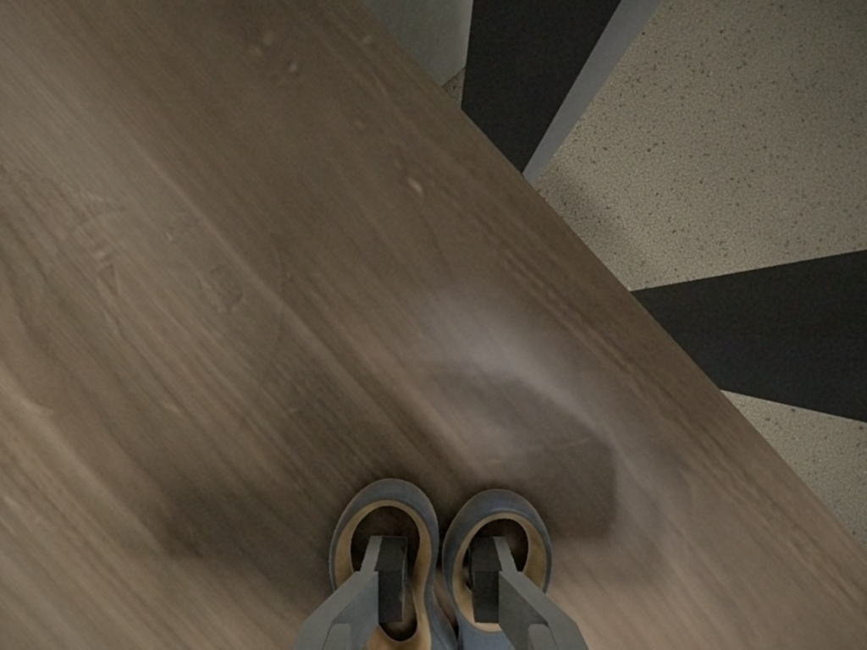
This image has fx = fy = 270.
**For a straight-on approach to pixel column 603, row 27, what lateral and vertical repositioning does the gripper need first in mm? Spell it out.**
Right one hundred thirty-seven millimetres, then up three hundred thirty-five millimetres.

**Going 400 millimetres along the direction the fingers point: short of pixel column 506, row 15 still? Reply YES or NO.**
NO.

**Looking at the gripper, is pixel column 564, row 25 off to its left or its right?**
Right.

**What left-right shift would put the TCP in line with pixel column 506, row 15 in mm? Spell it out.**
Right seventy-two millimetres.

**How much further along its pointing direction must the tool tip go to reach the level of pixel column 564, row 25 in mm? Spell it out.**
One hundred twenty-nine millimetres.

